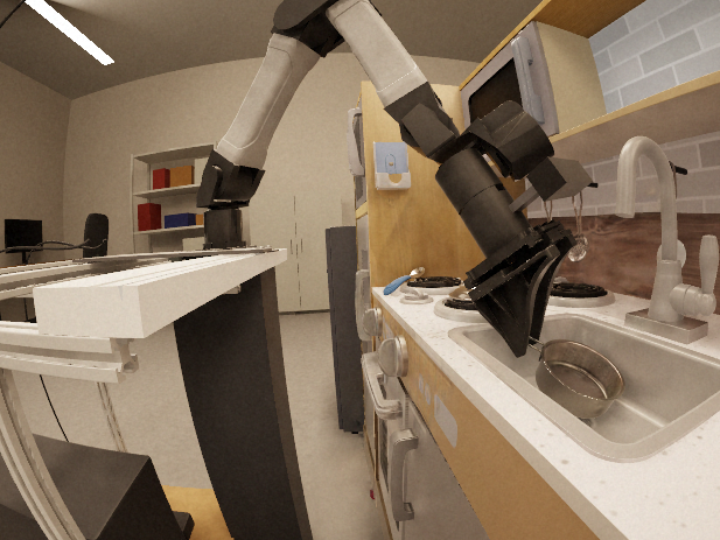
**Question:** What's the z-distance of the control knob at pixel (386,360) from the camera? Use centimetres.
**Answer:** approximately 43.3 cm

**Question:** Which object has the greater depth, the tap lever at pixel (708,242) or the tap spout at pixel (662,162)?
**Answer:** the tap spout

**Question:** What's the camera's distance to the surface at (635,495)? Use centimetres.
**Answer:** approximately 8.3 cm

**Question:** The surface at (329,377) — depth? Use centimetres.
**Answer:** approximately 172.5 cm

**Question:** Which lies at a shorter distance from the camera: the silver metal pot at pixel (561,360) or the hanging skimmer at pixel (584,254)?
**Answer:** the silver metal pot

